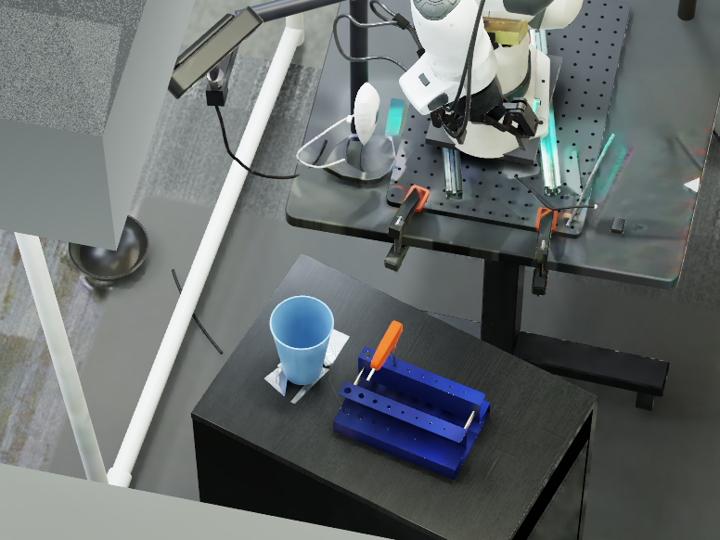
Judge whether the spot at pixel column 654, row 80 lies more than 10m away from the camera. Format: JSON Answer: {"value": false}
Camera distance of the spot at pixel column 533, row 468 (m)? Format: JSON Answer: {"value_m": 4.55}
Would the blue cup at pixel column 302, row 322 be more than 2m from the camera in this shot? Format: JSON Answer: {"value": true}
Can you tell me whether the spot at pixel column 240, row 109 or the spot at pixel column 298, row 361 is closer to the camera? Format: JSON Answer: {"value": "spot at pixel column 298, row 361"}
